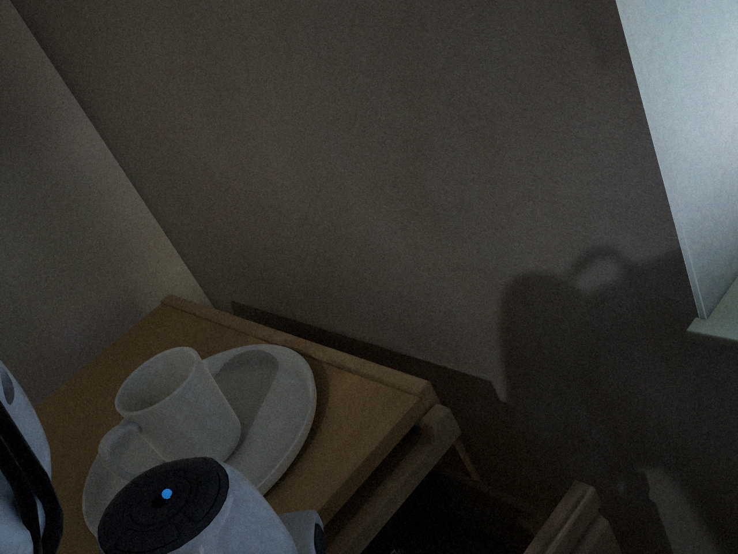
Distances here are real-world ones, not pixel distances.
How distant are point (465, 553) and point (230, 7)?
1.910ft

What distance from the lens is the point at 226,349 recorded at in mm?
936

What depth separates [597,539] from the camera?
640 millimetres

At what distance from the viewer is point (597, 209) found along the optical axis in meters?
0.579

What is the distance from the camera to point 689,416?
66.2 centimetres

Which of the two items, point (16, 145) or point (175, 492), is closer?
point (175, 492)

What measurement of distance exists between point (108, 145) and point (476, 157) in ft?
2.554

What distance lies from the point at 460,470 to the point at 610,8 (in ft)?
1.666

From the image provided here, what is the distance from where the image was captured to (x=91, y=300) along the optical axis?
124.3 centimetres

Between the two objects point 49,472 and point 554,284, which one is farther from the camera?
point 554,284

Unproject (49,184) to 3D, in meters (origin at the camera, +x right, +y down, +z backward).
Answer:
(-0.489, -0.141, -1.177)

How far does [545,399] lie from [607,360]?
5.18 inches

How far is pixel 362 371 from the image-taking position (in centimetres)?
77.6

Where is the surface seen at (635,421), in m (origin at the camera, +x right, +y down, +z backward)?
(0.251, 0.136, -0.722)

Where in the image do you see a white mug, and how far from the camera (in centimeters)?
[174, 407], 69.4 centimeters

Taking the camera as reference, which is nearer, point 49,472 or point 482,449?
point 49,472

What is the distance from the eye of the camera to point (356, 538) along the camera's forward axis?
659 mm

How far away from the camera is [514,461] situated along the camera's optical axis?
0.955 metres
